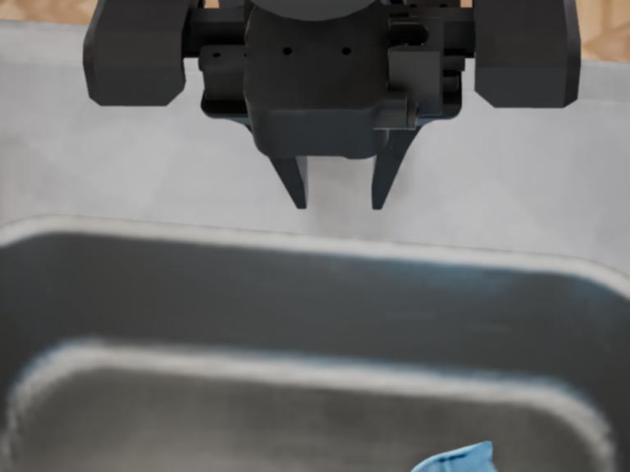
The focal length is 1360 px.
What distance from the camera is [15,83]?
0.783 m

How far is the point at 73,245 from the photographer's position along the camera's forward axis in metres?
0.751

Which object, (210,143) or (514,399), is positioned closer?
(210,143)

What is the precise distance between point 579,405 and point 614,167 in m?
0.155

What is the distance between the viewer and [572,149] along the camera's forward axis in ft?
2.453

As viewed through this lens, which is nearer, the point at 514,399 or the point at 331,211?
the point at 331,211

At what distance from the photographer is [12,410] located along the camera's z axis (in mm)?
821

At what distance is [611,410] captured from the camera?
79.2 centimetres

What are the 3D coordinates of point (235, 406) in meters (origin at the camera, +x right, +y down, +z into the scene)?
(-0.049, 0.103, 0.823)

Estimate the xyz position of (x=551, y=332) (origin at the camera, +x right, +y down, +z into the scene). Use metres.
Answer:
(0.135, 0.055, 0.771)

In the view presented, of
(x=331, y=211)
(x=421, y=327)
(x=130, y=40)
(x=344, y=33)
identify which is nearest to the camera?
(x=344, y=33)

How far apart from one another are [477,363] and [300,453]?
11.8 centimetres

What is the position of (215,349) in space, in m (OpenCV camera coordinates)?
(-0.061, 0.070, 0.832)

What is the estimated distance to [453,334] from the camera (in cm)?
78.7

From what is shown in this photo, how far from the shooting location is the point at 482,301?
751 mm

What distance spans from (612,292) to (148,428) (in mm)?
291

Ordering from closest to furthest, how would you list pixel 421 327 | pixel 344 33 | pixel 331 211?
pixel 344 33 < pixel 331 211 < pixel 421 327

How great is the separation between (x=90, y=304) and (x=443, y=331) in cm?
20.9

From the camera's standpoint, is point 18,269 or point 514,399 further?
point 514,399

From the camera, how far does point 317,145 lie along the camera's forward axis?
18.33 inches

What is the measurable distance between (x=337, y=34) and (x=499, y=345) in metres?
0.370

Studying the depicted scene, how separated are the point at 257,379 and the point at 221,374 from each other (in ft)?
0.074

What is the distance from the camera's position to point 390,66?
0.448 meters
